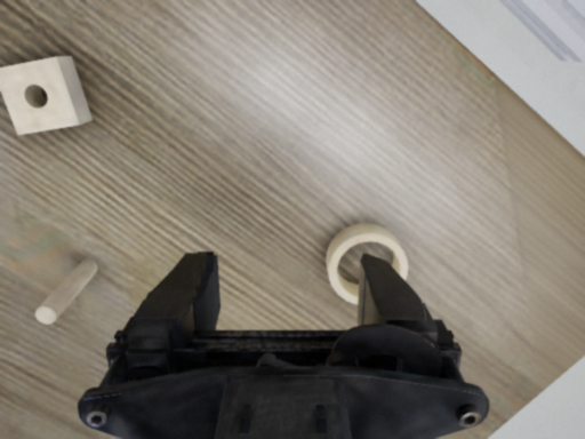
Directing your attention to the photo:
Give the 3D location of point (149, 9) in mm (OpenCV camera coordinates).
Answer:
(-63, -92, 204)

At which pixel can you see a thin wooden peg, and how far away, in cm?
(70, 286), 22.0 cm

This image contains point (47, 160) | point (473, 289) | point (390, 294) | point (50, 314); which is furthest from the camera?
point (473, 289)

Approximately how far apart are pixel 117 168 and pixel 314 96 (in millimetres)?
103

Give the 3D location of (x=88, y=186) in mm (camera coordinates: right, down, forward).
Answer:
(-102, -16, 232)

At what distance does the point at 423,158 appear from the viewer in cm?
22.9

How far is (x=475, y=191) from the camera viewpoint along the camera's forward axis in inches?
9.27

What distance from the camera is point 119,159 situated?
0.746ft

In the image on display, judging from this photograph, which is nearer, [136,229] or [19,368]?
[136,229]

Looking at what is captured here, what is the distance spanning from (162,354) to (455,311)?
0.614ft

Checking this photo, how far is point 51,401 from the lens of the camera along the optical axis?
278 millimetres

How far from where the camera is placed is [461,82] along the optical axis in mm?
217

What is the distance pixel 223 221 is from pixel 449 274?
0.125m

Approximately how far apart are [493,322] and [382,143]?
0.124 meters

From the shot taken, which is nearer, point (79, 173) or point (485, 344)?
point (79, 173)

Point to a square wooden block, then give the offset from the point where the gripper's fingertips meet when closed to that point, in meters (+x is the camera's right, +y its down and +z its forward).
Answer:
(26, 82), offset (-0.113, -0.083, 0.026)

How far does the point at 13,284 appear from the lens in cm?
25.0

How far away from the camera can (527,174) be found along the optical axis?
23.3cm

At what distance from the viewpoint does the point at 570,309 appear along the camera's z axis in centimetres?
26.0
